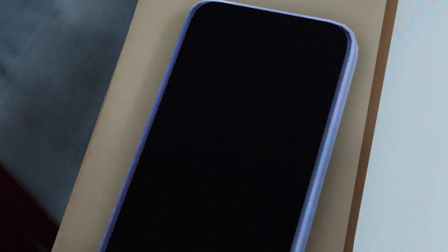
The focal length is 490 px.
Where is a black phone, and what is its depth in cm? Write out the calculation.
Location: (261, 174)
Endpoints: (141, 135), (322, 185)
Size in pixels = sqrt((322 - 141)^2 + (185 - 135)^2) = 188 px
True size: about 7.7 cm
Depth = focal length * true size / size in pixels = 490 * 7.7 / 188 = 20.1 cm
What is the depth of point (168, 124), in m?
0.206
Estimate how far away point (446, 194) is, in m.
0.230
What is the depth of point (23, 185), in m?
0.468
